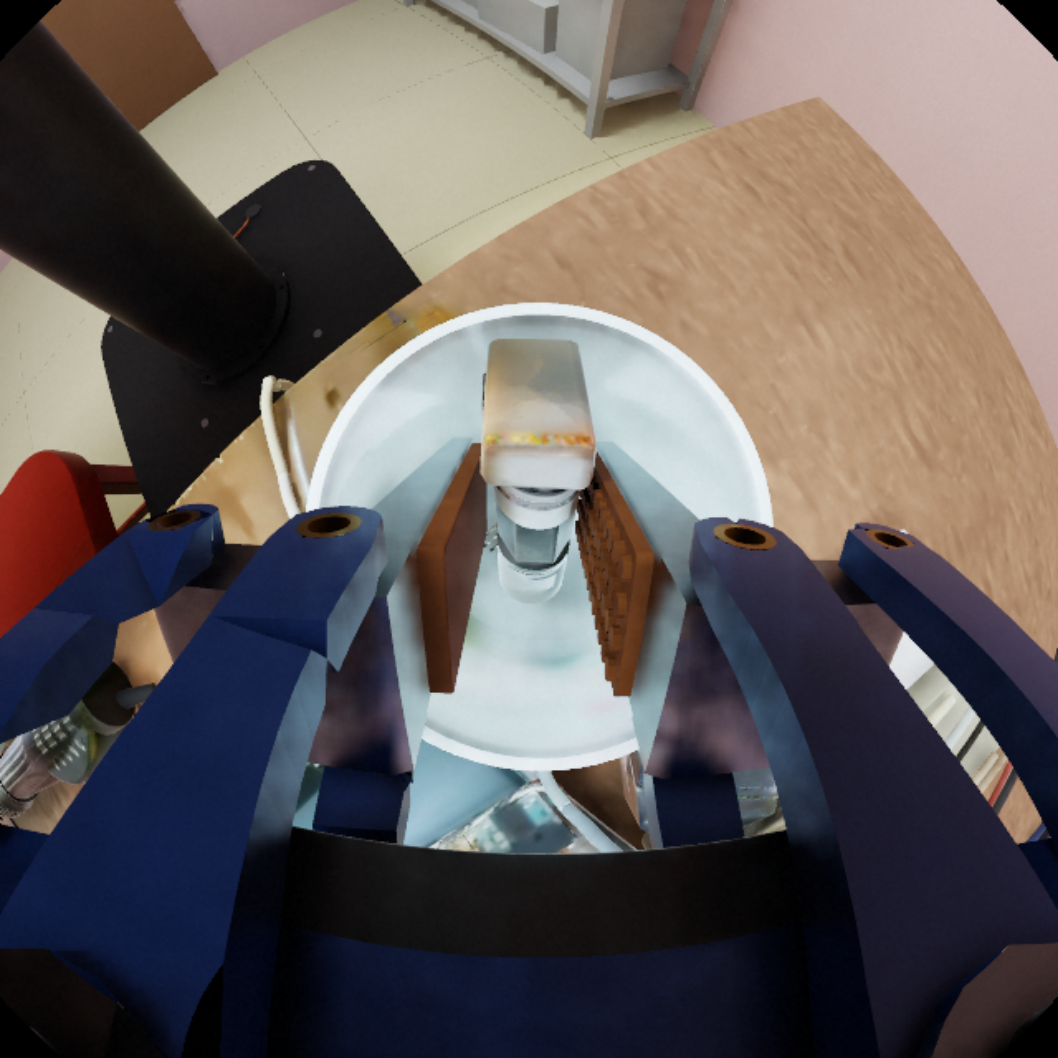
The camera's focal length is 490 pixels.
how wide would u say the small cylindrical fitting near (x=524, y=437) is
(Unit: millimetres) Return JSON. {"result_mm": 17}
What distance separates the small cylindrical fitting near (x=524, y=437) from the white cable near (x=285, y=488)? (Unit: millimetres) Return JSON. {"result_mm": 130}
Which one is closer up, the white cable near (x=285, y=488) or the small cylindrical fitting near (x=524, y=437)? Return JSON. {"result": "small cylindrical fitting"}
